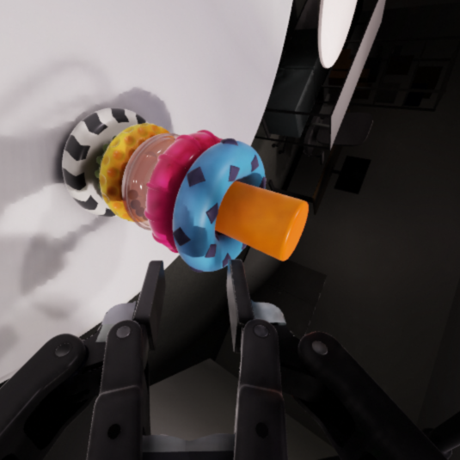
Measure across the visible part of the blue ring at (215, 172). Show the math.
Real size ≈ 8.9 cm
Opposite edges: (195, 271), (237, 141)
Size in pixels = √((237 - 195)² + (271 - 141)²) = 137 px
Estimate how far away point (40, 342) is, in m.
0.249
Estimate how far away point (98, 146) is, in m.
0.210
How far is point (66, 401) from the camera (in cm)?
8.7
